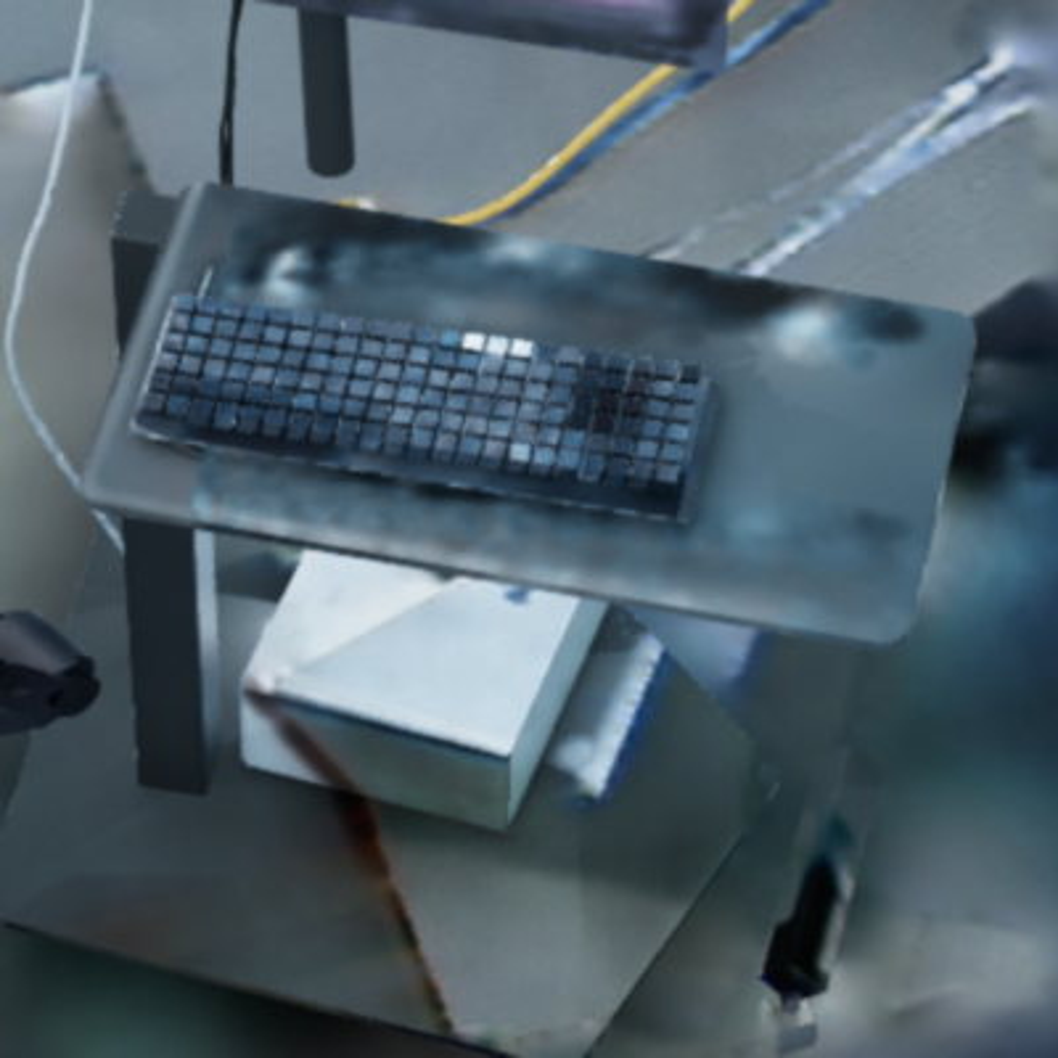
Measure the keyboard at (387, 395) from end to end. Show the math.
Actual size ≈ 43.9 cm
Edge pixels: (153, 359), (705, 446)
Size in the image = √((705 − 153)² + (446 − 359)²) = 559 px
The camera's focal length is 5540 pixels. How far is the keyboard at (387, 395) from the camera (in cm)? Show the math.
Distance = focal length × actual size / size in the image = 5540 × 43.9 / 559 = 435.1 cm
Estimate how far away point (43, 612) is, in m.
5.351
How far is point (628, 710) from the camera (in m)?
5.185
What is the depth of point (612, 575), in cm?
429.2
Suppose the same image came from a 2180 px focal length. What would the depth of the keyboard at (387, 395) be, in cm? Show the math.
Distance = focal length × actual size / size in the image = 2180 × 43.9 / 559 = 171.2 cm
